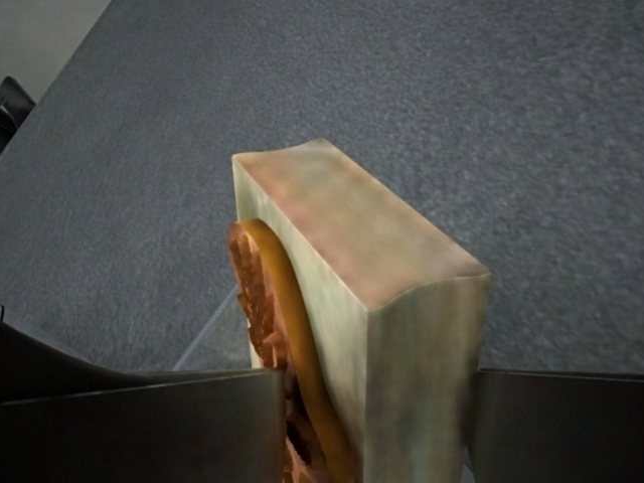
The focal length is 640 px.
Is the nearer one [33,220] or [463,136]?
[463,136]

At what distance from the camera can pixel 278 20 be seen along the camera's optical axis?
38.5 centimetres

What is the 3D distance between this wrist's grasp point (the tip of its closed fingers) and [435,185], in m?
0.15

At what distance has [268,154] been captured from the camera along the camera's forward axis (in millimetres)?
113

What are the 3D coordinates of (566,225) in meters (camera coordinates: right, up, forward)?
(0.074, 0.005, 0.193)

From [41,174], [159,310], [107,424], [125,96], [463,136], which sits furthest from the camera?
[41,174]

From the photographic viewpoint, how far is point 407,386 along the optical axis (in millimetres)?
86

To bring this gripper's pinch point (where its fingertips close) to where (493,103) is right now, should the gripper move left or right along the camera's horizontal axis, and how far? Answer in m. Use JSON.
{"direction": "right", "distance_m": 0.057}

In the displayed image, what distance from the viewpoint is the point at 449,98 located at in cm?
25.4

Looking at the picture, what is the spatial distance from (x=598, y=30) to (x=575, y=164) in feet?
0.17

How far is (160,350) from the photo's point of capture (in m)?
0.31

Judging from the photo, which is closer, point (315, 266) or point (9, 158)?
point (315, 266)

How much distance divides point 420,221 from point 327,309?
1.9 cm

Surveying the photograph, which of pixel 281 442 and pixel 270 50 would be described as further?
pixel 270 50

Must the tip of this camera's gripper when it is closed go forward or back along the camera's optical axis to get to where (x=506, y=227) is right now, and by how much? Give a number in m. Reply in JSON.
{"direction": "forward", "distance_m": 0.109}

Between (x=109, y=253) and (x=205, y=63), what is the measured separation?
0.14 meters

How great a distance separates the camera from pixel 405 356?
8.3 cm

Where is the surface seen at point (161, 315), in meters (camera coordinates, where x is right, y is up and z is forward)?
(-0.081, -0.037, 0.325)

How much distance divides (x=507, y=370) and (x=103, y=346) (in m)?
0.31

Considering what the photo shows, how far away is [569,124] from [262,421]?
0.570 feet

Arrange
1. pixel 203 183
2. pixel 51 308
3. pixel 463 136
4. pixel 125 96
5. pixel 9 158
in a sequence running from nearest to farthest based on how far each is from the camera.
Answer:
1. pixel 463 136
2. pixel 203 183
3. pixel 51 308
4. pixel 125 96
5. pixel 9 158

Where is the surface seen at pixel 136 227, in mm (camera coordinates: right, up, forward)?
(-112, 8, 389)

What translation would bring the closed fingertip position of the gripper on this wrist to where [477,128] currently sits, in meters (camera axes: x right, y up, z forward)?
(0.051, 0.065, 0.138)

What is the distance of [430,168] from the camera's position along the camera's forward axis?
0.798ft

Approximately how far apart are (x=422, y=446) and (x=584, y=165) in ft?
0.44

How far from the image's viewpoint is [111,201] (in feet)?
1.42

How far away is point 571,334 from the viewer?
17.8 centimetres
